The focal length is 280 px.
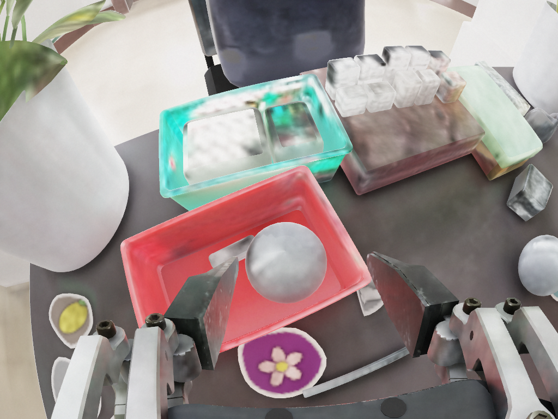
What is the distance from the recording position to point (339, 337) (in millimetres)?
192

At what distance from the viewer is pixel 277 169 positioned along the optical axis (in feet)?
0.664

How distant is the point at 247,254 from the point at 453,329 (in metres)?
0.136

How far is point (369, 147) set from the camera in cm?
21.9

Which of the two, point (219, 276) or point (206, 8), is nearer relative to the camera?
point (219, 276)

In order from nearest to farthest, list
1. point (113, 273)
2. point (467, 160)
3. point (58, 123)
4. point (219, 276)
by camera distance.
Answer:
point (219, 276), point (58, 123), point (113, 273), point (467, 160)

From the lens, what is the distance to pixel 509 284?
196 mm

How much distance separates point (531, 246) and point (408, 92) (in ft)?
0.589

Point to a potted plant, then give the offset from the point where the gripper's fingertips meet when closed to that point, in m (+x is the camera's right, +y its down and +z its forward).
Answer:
(43, 220), offset (-0.178, -0.017, 0.017)

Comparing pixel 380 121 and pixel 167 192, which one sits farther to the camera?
pixel 380 121

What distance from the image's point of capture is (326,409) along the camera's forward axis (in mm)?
37

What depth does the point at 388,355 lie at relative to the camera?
0.591 feet

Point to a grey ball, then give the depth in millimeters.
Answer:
(291,274), 161 millimeters

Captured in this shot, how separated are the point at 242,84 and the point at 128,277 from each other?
1.857 feet

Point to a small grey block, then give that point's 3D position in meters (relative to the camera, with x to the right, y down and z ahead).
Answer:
[534,186], at (0.261, -0.023, 0.203)

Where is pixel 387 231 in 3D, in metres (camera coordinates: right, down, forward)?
(0.093, 0.019, 0.227)

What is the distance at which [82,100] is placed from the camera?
0.175m

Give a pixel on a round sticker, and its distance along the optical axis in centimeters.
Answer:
(65, 309), 20.2 centimeters

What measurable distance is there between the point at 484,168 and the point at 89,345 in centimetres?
33.9

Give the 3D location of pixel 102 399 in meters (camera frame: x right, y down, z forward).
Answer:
(-0.152, 0.163, 0.169)

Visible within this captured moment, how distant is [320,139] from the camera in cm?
21.8
